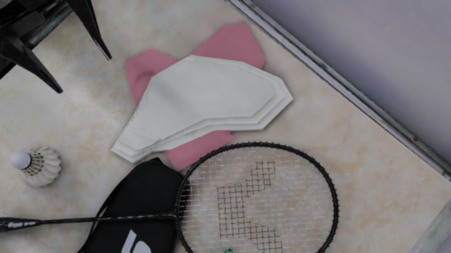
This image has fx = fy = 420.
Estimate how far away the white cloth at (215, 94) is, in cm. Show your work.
Actual size ≈ 25.9 cm
Opposite edges: (131, 117), (279, 78)
Size in the image = √((279 - 131)² + (117 - 78)²) = 153 px
Depth = focal length × actual size / size in the image = 420 × 25.9 / 153 = 71.1 cm
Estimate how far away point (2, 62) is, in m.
0.75
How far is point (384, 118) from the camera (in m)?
0.77
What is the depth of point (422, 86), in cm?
64.7
